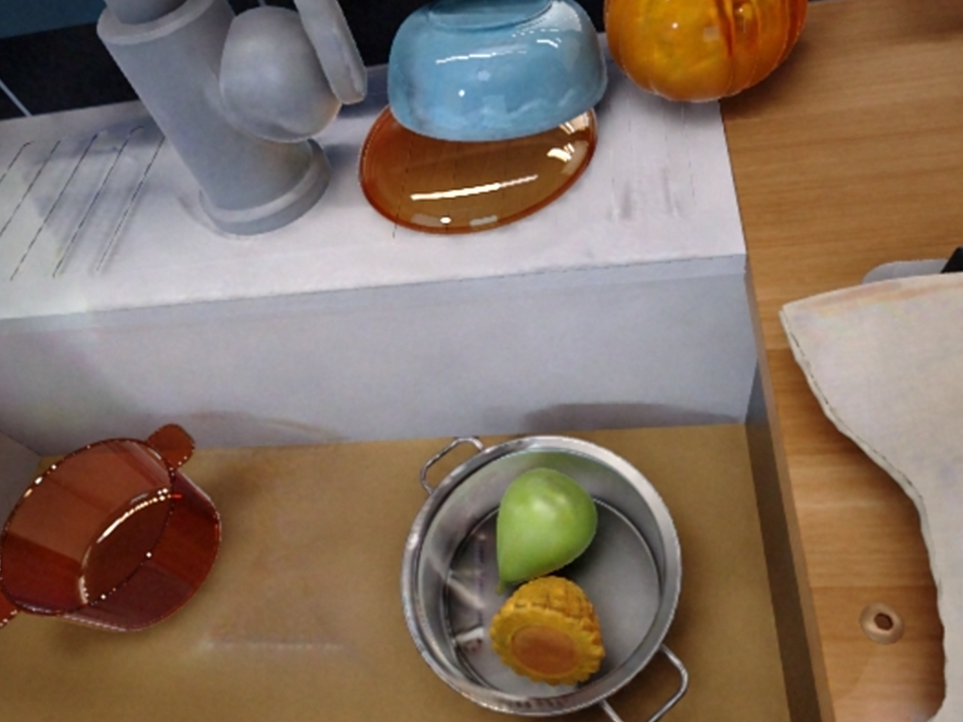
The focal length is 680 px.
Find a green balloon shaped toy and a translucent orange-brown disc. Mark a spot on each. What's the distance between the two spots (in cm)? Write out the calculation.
Green balloon shaped toy: pixel (541, 507), depth: about 23.3 cm
Translucent orange-brown disc: pixel (463, 172), depth: about 21.8 cm
Offset in the image plane: about 11.3 cm
Depth offset = 23.3 - 21.8 = 1.5 cm
Total distance = sqrt(offset in the image plane^2 + depth offset^2) = sqrt(11.3^2 + 1.5^2) = 11.4 cm
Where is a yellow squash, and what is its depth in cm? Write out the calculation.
Location: (547, 618)
Edge pixels: (517, 591), (581, 681)
Size in the image = sqrt((581 - 517)^2 + (681 - 591)^2) = 110 px
Real size: about 3.7 cm
Depth = focal length * real size / size in the image = 680 * 3.7 / 110 = 22.9 cm
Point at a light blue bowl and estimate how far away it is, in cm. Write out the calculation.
Location: (549, 61)
Edge pixels: (389, 63), (604, 63)
Size in the image = 604 - 389 = 215 px
Real size: about 7.2 cm
Depth = focal length * real size / size in the image = 680 * 7.2 / 215 = 22.8 cm
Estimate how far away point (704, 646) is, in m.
0.24
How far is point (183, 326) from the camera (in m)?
0.24
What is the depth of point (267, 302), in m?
0.23
